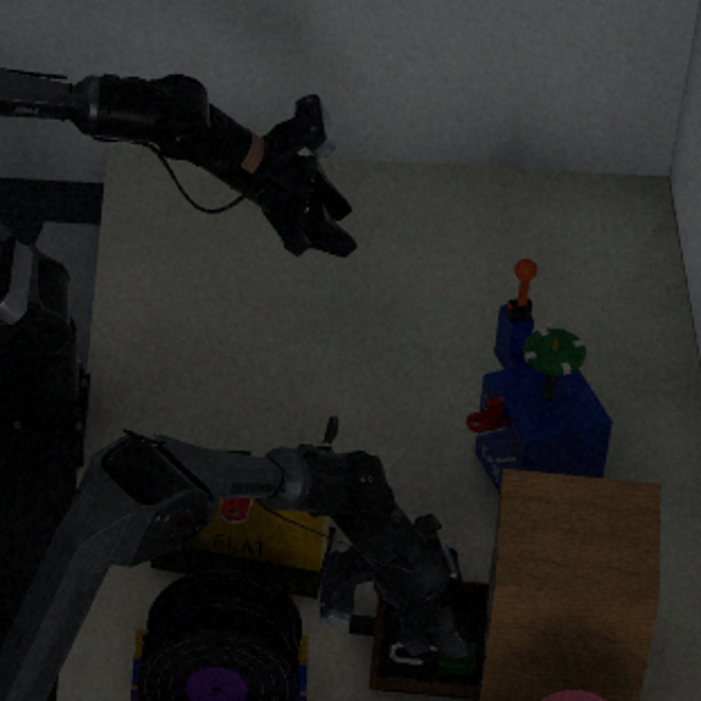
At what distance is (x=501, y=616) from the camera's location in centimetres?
244.2

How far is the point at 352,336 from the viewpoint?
2.929 metres

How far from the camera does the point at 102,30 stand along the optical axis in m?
3.041

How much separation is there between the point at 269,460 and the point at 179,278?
2.314 feet

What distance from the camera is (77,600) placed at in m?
2.200

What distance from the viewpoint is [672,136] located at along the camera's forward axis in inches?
122.95

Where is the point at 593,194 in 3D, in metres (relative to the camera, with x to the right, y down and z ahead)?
(0.292, -0.186, 3.132)

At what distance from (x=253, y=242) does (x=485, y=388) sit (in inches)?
17.22

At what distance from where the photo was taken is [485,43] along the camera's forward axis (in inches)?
119.65

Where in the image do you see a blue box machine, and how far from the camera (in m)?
(539, 431), 2.663 m

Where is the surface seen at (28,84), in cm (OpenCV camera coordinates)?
(-30.9, -25.4, 251.0)

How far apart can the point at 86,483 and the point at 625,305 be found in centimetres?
96.6

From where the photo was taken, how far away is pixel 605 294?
3.002m

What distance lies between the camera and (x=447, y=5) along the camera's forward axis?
3.004m

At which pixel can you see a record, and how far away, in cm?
(231, 657), 241.5 cm
